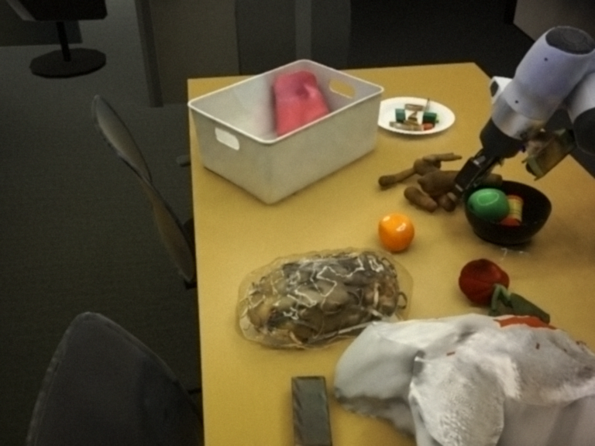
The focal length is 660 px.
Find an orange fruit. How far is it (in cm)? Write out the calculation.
Pixel: (400, 235)
Edge pixels: (396, 213), (396, 250)
Apparent size = 250 - 213 = 37 px
Real size ≈ 7.5 cm
Distance = focal length * real size / apparent size = 660 * 7.5 / 37 = 133.8 cm
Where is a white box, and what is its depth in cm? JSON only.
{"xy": [252, 152], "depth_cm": 136.5}
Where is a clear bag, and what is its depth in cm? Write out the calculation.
Pixel: (327, 290)
Edge pixels: (235, 309), (413, 288)
Apparent size = sqrt((413 - 235)^2 + (309 - 288)^2) = 179 px
Real size ≈ 29.4 cm
Distance = focal length * real size / apparent size = 660 * 29.4 / 179 = 108.4 cm
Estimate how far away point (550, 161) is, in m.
1.069
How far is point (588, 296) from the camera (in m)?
1.165
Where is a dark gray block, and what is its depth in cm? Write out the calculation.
Pixel: (304, 389)
Edge pixels: (292, 412), (328, 410)
Apparent size = sqrt((328 - 292)^2 + (412 - 410)^2) = 36 px
Real size ≈ 5.0 cm
Distance = focal length * real size / apparent size = 660 * 5.0 / 36 = 91.7 cm
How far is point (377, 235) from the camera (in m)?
1.322
